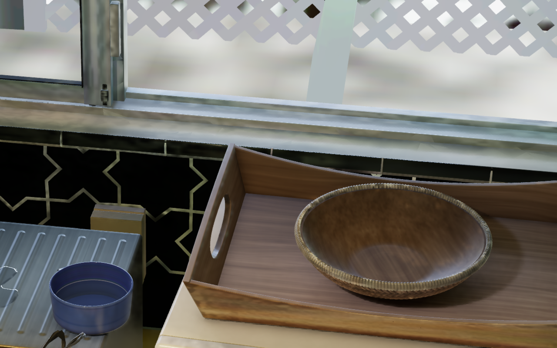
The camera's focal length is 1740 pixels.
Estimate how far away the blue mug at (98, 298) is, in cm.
221.8
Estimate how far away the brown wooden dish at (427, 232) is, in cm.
219.7
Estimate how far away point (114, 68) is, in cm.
258.4
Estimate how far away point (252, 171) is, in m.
2.416
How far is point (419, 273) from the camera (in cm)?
223.5
